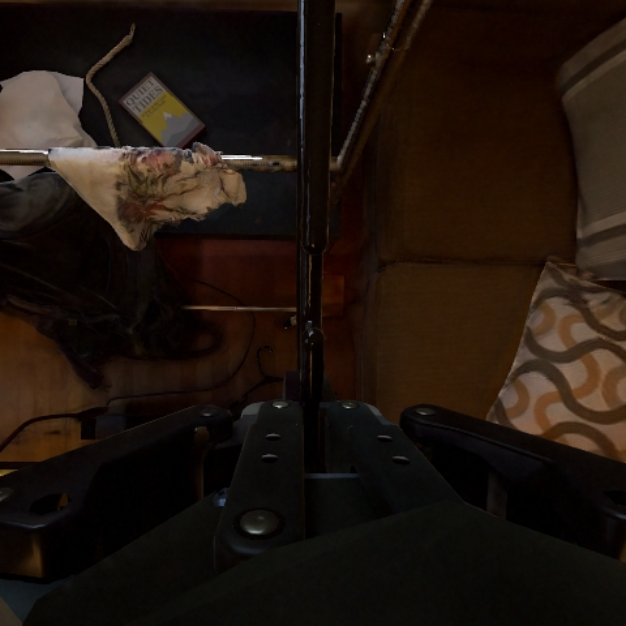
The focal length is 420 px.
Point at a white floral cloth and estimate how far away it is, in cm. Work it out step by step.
Position in the image: (172, 189)
Edge pixels: (82, 199), (246, 193)
Apparent size = sqrt((246 - 82)^2 + (199 - 193)^2) = 164 px
Physical size: about 24.8 cm
Depth = focal length * physical size / apparent size = 420 * 24.8 / 164 = 63.5 cm
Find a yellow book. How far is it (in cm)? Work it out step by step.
Position in the image: (145, 111)
Edge pixels: (146, 131), (178, 99)
Apparent size = sqrt((178 - 146)^2 + (131 - 99)^2) = 45 px
Physical size: about 10.7 cm
Depth = focal length * physical size / apparent size = 420 * 10.7 / 45 = 99.9 cm
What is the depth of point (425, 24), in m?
1.017
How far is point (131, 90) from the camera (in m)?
0.980
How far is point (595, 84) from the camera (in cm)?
94.2
